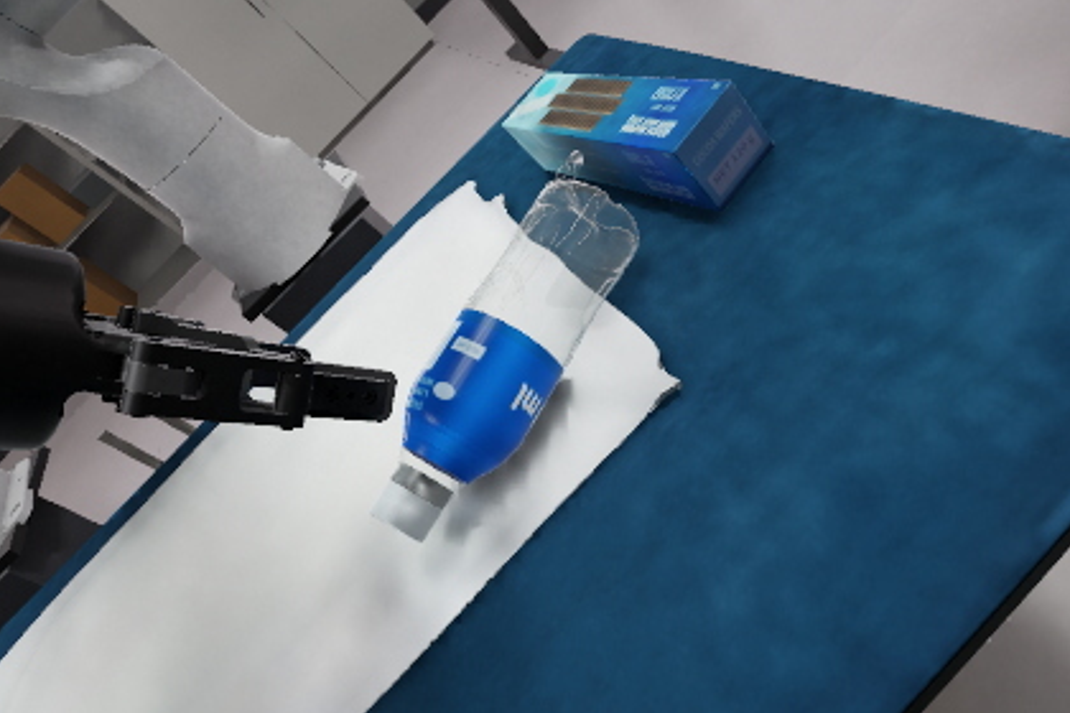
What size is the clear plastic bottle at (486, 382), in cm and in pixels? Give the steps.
True span ≈ 18.0 cm
Endpoints: (416, 493), (606, 195)
Span in pixels = √((606 - 416)² + (493 - 195)²) = 353 px
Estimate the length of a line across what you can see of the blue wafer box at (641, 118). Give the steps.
True span ≈ 7.0 cm
Endpoints: (625, 188), (652, 76)
Span in pixels = √((652 - 625)² + (188 - 76)²) = 115 px
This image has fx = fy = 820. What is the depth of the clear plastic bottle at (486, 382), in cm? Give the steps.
Depth = focal length × true span / span in pixels = 820 × 18.0 / 353 = 41.8 cm
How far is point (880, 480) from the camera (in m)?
0.298
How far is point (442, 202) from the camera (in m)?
0.702
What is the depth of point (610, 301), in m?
0.469
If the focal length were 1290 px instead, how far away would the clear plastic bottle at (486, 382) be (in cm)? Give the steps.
Depth = focal length × true span / span in pixels = 1290 × 18.0 / 353 = 65.8 cm
